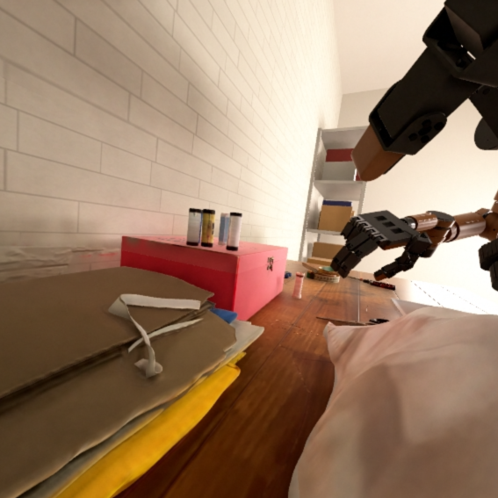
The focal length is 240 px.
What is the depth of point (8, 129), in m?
0.329
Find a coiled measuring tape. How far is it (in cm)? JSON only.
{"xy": [330, 277], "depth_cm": 76.4}
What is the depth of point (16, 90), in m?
0.330
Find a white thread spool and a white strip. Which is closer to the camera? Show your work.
White thread spool: pixel (194, 232), depth ≈ 36.0 cm
White strip: pixel (152, 370), depth ≈ 14.3 cm
Depths: 14.3 < 36.0
Answer: white strip
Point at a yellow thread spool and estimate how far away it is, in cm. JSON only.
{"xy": [210, 231], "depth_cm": 36.6}
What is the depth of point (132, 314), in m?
0.206
